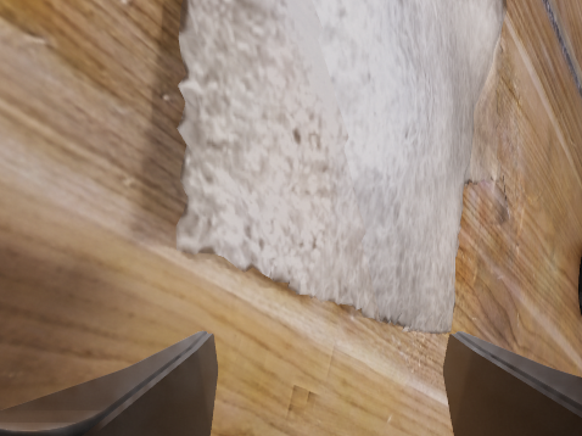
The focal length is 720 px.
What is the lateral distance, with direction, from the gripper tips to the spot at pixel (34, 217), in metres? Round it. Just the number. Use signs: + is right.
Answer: -0.08
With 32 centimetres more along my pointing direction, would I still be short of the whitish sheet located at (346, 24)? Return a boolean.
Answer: false
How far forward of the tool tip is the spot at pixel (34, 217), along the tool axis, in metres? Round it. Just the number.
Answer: 0.06
